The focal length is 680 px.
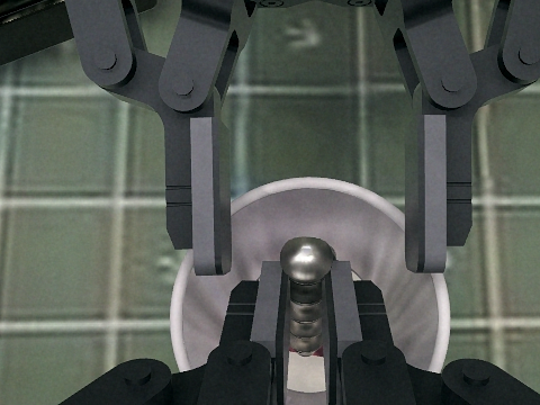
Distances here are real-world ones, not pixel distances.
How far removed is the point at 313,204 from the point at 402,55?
50mm

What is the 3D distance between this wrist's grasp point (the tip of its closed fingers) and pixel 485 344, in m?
0.118

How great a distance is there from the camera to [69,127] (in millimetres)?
283

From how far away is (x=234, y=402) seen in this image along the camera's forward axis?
0.117 metres

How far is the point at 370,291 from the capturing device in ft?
0.523

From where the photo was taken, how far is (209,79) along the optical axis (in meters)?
0.160

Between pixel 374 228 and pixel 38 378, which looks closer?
pixel 374 228

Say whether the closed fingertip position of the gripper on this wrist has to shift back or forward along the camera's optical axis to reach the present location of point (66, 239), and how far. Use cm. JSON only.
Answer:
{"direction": "forward", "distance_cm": 10.7}

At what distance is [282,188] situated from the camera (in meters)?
0.184

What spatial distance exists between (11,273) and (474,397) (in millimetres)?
207

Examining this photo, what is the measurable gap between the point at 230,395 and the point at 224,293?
0.105 metres

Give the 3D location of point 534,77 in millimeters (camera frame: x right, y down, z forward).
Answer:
(62, -29, 156)

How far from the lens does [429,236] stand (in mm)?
157

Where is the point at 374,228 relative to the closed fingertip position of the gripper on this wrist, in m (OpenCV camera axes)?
(0.022, -0.018, 0.033)

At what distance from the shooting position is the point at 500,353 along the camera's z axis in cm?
25.4

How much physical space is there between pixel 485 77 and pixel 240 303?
80 millimetres

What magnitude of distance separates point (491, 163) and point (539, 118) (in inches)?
1.11

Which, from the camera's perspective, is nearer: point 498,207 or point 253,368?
point 253,368

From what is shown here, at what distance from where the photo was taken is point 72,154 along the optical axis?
280 mm

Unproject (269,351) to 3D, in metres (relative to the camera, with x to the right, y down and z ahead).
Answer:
(0.000, 0.030, 0.136)

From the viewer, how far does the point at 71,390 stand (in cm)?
26.1

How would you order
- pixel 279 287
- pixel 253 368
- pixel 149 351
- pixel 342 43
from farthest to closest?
pixel 342 43, pixel 149 351, pixel 279 287, pixel 253 368

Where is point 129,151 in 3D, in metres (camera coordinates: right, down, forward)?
(-0.057, -0.021, 0.279)

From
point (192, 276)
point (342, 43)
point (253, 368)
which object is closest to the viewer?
point (253, 368)

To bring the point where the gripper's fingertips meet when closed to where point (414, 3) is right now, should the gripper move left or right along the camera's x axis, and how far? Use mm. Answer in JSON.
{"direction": "right", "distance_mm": 24}

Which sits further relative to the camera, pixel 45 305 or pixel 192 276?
pixel 45 305

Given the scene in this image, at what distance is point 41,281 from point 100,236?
28 millimetres
